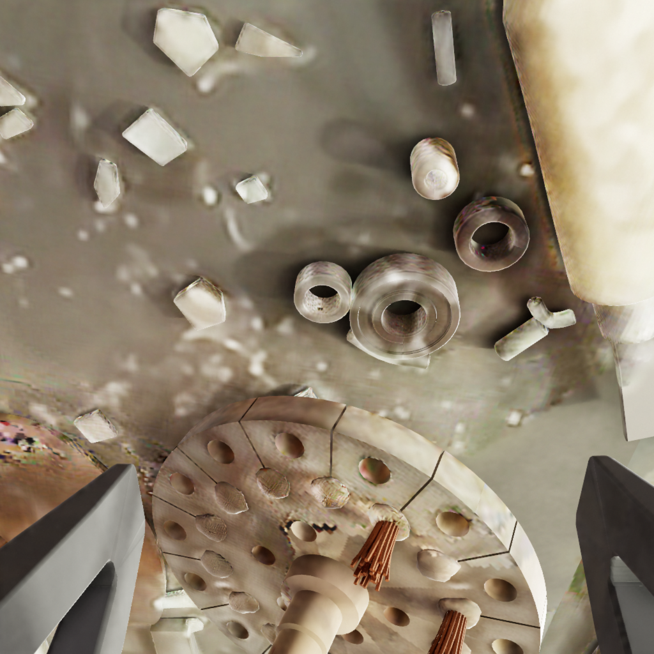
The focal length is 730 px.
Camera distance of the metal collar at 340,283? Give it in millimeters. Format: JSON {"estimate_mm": 199}
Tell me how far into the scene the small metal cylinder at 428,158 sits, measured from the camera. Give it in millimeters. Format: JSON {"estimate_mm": 173}
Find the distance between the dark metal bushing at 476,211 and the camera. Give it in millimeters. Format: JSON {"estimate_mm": 186}
